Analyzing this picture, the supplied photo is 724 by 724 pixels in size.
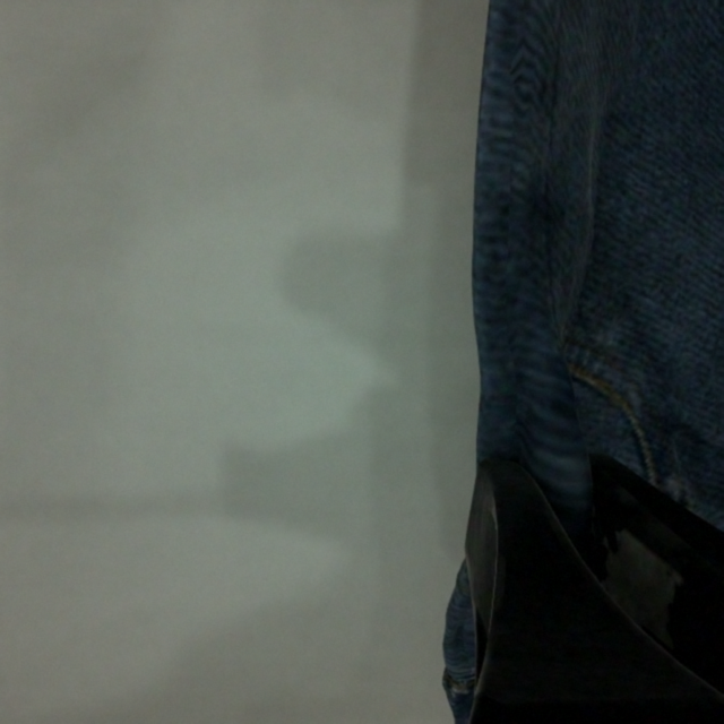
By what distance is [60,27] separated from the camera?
21.5cm

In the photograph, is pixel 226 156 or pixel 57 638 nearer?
pixel 226 156

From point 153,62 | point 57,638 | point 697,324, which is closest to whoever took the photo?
point 697,324

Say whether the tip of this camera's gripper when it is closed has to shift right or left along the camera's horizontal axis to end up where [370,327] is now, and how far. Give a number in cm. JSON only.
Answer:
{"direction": "left", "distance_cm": 2.9}

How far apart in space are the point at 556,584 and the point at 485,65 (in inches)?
3.00

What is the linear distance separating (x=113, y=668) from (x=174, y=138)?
7.17 inches

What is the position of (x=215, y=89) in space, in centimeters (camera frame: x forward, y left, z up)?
(22.1, 4.6, 8.5)

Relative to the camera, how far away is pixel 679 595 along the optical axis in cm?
9.2

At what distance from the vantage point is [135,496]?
0.240 meters

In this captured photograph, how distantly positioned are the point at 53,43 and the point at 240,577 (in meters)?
0.183

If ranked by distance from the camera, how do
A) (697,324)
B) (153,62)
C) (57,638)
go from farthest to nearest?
(57,638), (153,62), (697,324)

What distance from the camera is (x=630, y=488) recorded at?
11.0 centimetres

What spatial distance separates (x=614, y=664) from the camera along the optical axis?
0.212 feet

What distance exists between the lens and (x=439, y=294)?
0.778 ft

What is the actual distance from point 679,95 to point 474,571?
0.455ft

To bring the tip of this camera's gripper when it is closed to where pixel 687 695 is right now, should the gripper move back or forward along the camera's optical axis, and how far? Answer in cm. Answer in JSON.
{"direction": "back", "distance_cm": 6.8}

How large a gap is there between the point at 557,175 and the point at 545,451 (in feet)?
0.170

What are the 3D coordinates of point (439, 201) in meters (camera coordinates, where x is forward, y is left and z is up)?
(0.232, -0.025, 0.053)

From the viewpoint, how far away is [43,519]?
0.782ft

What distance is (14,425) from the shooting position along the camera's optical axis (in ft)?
0.763

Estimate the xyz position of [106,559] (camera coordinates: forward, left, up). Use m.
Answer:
(0.242, 0.087, -0.068)

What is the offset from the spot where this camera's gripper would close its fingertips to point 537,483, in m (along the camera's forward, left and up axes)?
(-0.012, 0.003, 0.006)

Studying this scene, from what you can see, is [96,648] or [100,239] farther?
[96,648]

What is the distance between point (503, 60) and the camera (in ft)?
0.358

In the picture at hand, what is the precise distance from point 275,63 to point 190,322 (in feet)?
0.283

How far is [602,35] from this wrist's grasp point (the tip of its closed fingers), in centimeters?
9.6

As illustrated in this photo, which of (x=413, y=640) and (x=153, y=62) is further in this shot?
(x=413, y=640)
